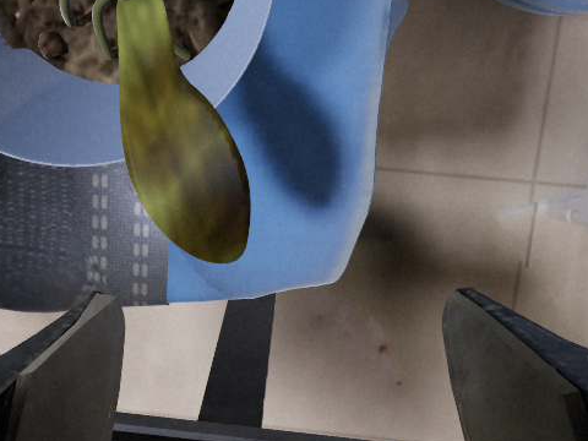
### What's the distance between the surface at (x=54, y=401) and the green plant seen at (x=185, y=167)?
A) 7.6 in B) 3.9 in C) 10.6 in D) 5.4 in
A

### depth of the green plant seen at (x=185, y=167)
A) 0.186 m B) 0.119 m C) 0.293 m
C

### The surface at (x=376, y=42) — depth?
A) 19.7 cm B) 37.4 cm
B

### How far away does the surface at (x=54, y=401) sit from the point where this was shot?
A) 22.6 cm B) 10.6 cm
B

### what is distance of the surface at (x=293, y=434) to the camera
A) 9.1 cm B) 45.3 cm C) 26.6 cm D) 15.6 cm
B

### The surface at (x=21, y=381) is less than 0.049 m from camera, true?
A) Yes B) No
B

